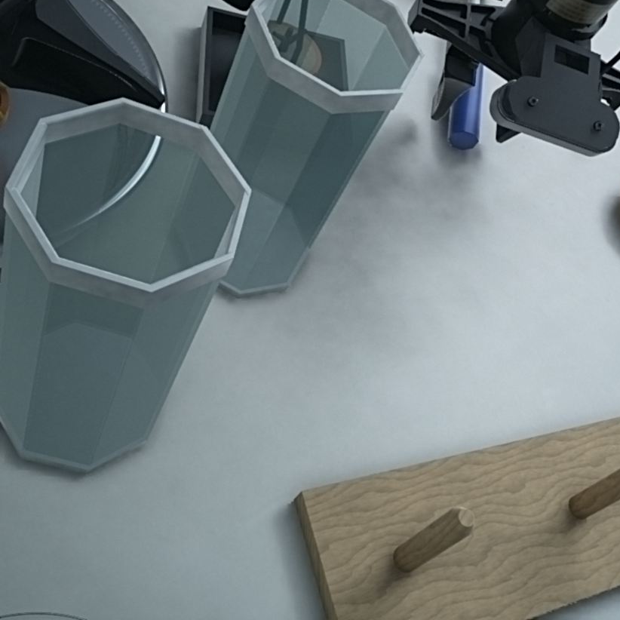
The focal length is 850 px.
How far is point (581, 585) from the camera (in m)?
0.467
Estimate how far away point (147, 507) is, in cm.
41.6
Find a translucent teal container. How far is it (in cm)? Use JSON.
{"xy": [142, 180], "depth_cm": 35.2}
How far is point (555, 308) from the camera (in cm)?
59.8
